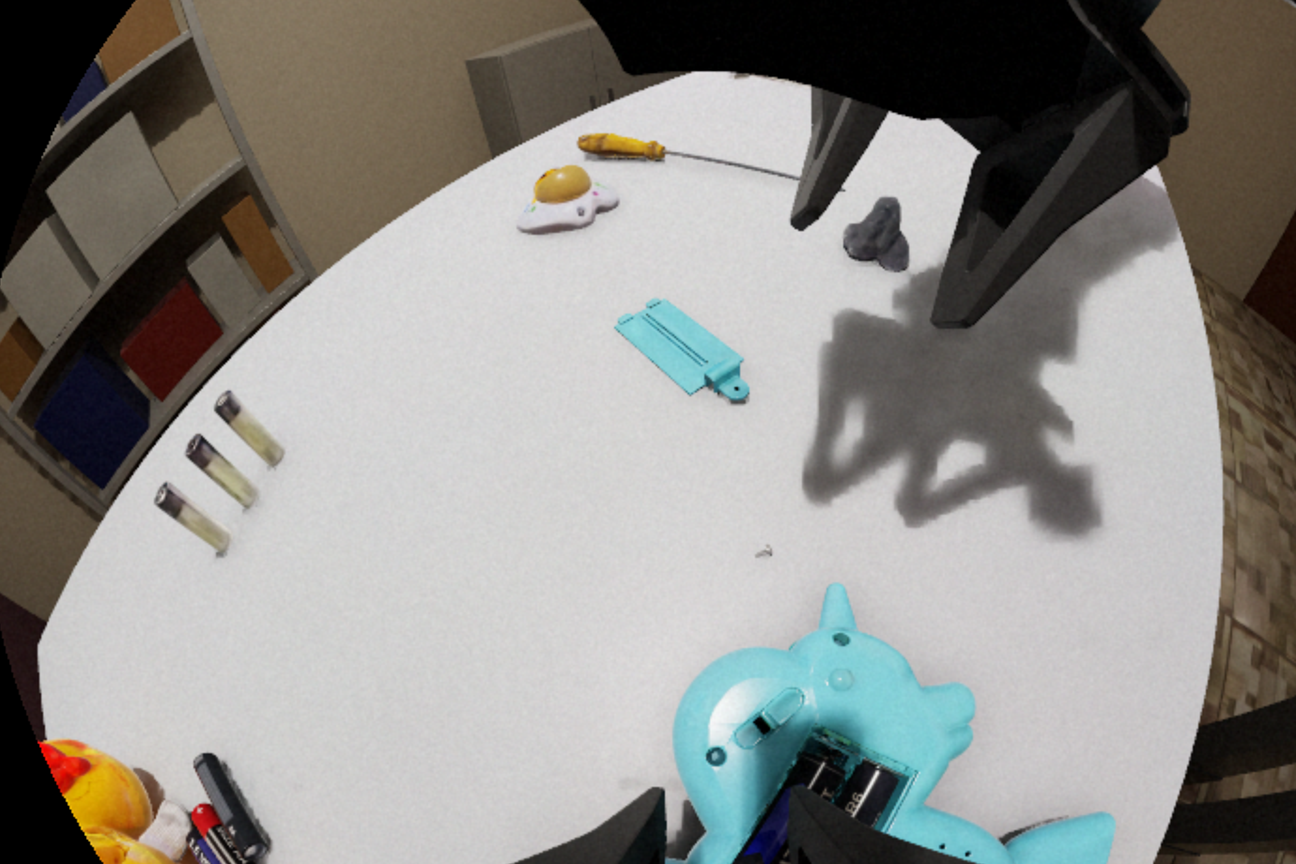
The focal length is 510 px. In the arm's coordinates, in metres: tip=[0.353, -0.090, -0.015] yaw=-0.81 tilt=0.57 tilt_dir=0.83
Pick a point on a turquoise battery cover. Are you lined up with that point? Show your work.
Turquoise battery cover: pixel (690, 367)
Where the gripper would land: (728, 804)
Offset right in the picture ≈ -0.016 m
Offset up in the picture ≈ 0.164 m
Picture right, in the arm's axes = (cos(yaw), sin(yaw)) = (cos(-0.81), sin(-0.81)) = (0.689, -0.724)
Picture up, in the arm's axes = (-sin(yaw), cos(yaw)) = (0.724, 0.689)
Move = offset right · picture right + offset up · picture up = -0.016 · (0.689, -0.724) + 0.164 · (0.724, 0.689) = (0.108, 0.125) m
Target = tip + move = (0.353, -0.090) + (0.108, 0.125) = (0.461, 0.035) m
Distance to move = √(0.108² + 0.125²) = 0.165 m
Lined up (within 0.02 m)? 0.165 ≥ 0.02, so no
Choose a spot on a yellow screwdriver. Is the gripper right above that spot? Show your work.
Yellow screwdriver: pixel (650, 149)
Where the gripper would land: (728, 804)
Offset right in the picture ≈ -0.055 m
Offset up in the picture ≈ 0.392 m
Picture right, in the arm's axes = (cos(yaw), sin(yaw)) = (cos(-0.81), sin(-0.81)) = (0.689, -0.724)
Picture up, in the arm's axes = (-sin(yaw), cos(yaw)) = (0.724, 0.689)
Move = offset right · picture right + offset up · picture up = -0.055 · (0.689, -0.724) + 0.392 · (0.724, 0.689) = (0.246, 0.310) m
Target = tip + move = (0.353, -0.090) + (0.246, 0.310) = (0.599, 0.220) m
Distance to move = √(0.246² + 0.310²) = 0.396 m
Lined up (within 0.02 m)? 0.396 ≥ 0.02, so no
